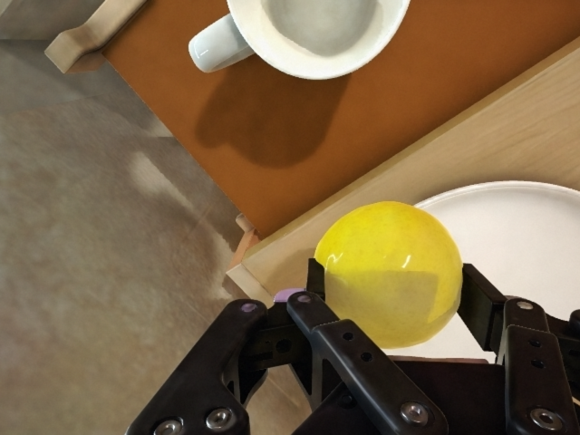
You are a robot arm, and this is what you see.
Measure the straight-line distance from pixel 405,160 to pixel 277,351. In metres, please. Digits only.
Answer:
0.186
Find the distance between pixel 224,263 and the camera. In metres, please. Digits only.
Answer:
0.498
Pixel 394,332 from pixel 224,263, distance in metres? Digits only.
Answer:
0.379
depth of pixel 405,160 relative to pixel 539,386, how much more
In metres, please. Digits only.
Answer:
0.182
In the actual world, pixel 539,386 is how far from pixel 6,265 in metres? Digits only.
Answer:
0.333
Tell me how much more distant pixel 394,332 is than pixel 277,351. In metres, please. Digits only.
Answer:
0.027
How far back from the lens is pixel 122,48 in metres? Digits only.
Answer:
0.281
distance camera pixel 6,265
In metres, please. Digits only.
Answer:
0.274
